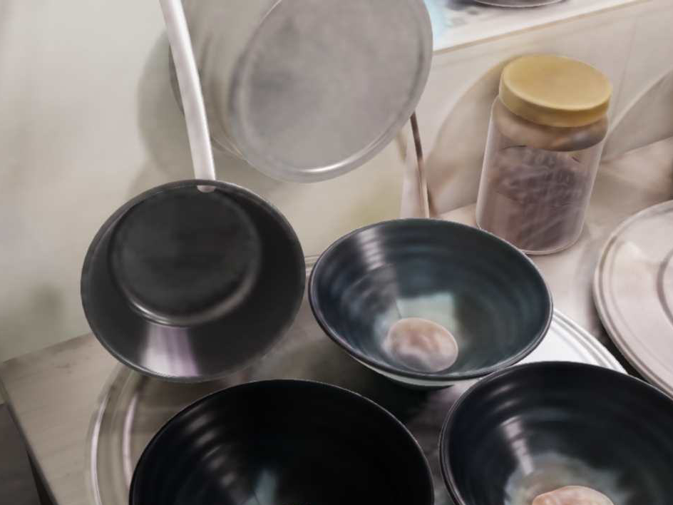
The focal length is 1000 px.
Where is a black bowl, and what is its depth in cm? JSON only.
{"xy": [271, 475], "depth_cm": 67.9}
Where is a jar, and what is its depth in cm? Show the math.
Location: (562, 115)
Edge pixels: (487, 140), (597, 168)
Apparent size = √((597 − 487)² + (168 − 140)²) = 114 px
True size ≈ 11.6 cm
Distance = focal length × true size ÷ apparent size = 1000 × 11.6 ÷ 114 = 101.8 cm
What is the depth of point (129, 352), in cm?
72.1
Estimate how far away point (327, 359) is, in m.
0.798
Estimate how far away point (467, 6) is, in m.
1.036
